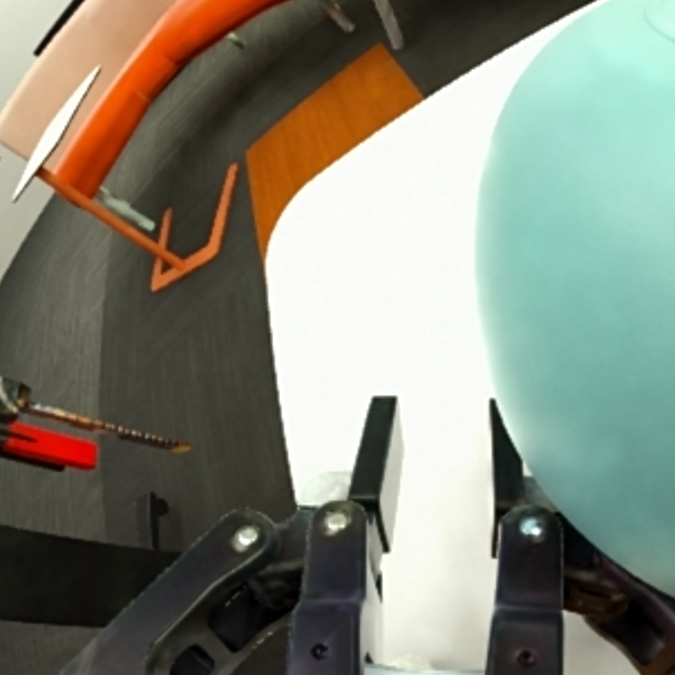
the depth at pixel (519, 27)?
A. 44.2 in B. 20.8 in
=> A. 44.2 in
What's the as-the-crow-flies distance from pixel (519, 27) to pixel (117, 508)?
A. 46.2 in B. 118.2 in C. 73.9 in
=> C. 73.9 in
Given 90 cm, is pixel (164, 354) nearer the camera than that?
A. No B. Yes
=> A. No
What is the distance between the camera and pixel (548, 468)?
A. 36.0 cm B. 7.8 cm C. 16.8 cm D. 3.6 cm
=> B. 7.8 cm
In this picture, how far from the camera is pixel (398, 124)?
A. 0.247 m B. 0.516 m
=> A. 0.247 m
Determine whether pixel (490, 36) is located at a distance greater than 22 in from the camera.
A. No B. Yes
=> B. Yes
